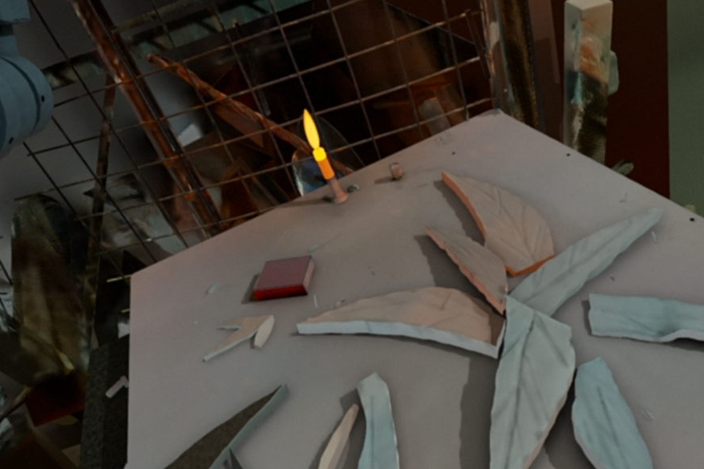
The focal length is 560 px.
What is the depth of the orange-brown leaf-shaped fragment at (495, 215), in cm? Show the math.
Real size ≈ 4.6 cm
Edge pixels: (478, 227), (521, 198)
Apparent size = √((521 - 478)² + (227 - 198)²) = 52 px
Distance from the camera = focal length × real size / apparent size = 560 × 4.6 / 52 = 49.5 cm
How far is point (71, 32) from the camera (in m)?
0.96
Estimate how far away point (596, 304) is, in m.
0.39
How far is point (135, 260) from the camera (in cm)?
82.3
